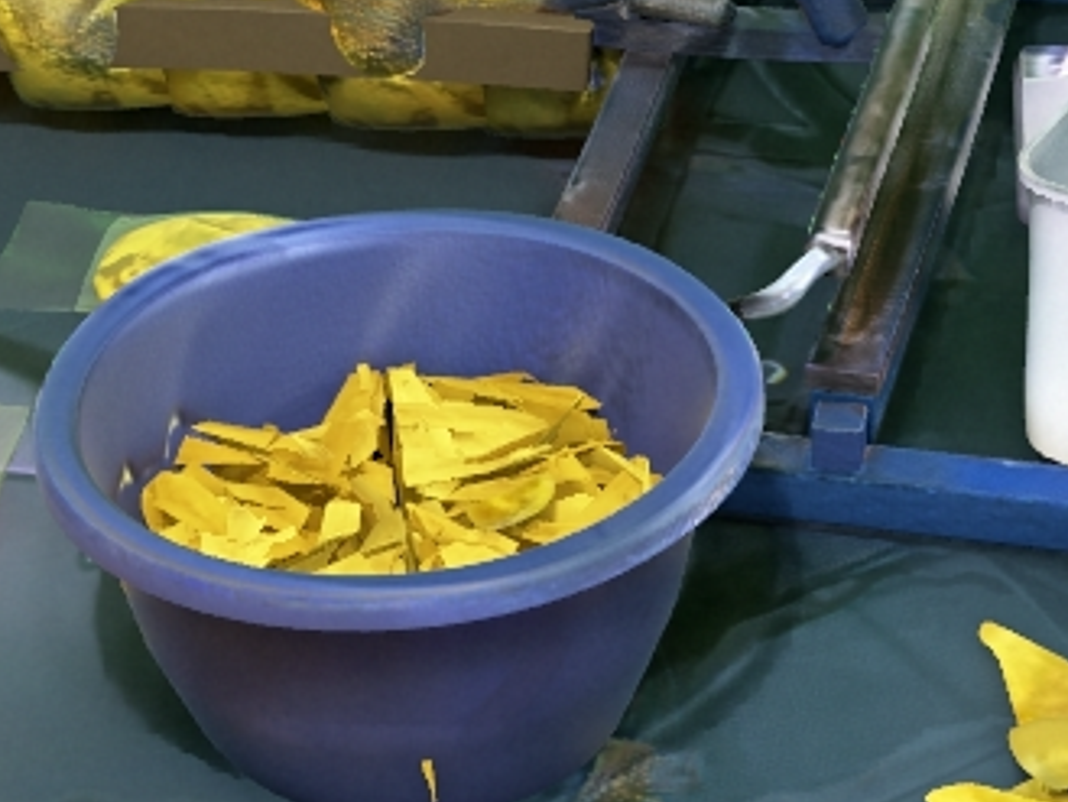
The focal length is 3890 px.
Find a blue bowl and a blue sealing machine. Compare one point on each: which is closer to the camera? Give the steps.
Blue bowl: at (212, 319), depth ≈ 152.9 cm
Blue sealing machine: at (926, 69), depth ≈ 174.2 cm
Depths: 152.9 < 174.2
Answer: blue bowl
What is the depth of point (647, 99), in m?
1.707
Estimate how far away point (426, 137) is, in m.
1.845
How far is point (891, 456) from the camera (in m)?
1.569
